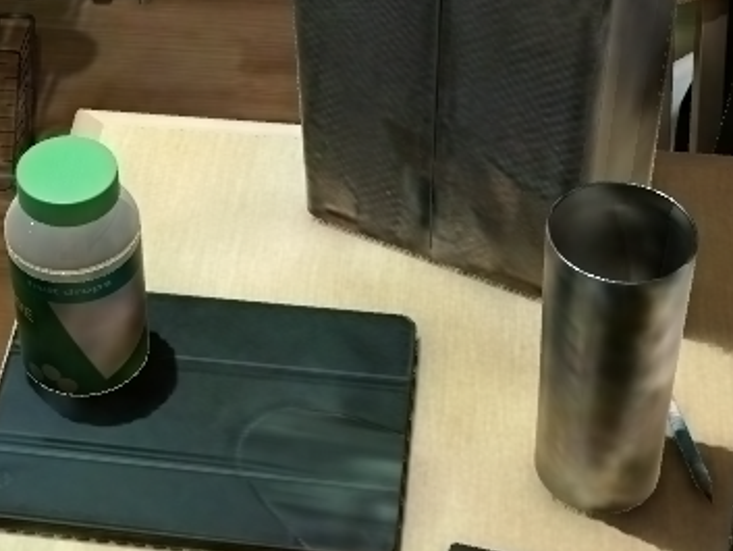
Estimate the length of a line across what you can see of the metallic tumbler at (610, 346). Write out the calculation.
Actual size ≈ 7.5 cm
Edges: (540, 343), (678, 350)
Apparent size = √((678 − 540)² + (350 − 343)²) = 138 px
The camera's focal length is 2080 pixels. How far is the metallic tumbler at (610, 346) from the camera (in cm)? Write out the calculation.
Distance = focal length × actual size / apparent size = 2080 × 7.5 / 138 = 113.0 cm
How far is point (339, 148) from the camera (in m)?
1.35
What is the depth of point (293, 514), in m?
1.20
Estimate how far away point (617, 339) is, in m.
1.11
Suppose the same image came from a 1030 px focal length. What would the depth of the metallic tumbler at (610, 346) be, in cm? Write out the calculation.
Distance = focal length × actual size / apparent size = 1030 × 7.5 / 138 = 56.0 cm
